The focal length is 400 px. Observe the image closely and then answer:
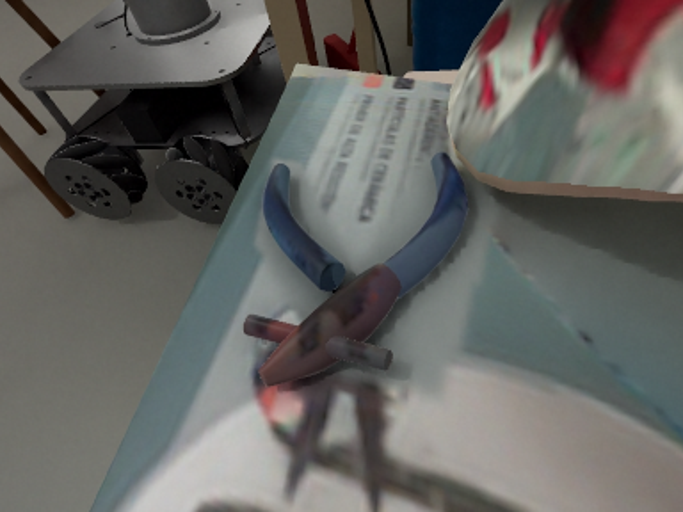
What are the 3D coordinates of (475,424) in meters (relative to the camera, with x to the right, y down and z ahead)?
(0.036, 0.044, 0.105)

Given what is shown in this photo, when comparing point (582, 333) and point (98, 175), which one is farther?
point (98, 175)

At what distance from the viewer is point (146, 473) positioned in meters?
0.111

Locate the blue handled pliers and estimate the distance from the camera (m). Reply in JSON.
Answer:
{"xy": [321, 342], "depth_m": 0.117}

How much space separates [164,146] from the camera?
87.1 cm

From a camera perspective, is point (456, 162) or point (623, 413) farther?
point (456, 162)

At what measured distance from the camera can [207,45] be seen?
82.0cm

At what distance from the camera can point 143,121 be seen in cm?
83.7

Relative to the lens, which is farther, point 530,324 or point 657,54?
point 530,324

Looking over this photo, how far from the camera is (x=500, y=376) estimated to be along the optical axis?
112 mm

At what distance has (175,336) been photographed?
5.41 inches

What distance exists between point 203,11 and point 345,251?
0.927 m

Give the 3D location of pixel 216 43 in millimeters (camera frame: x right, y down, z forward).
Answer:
(-248, -424, 820)

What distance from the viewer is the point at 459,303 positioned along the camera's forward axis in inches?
5.03

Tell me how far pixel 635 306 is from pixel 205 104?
997mm

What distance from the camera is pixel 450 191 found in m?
0.146

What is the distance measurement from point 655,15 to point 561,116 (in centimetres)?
2.8
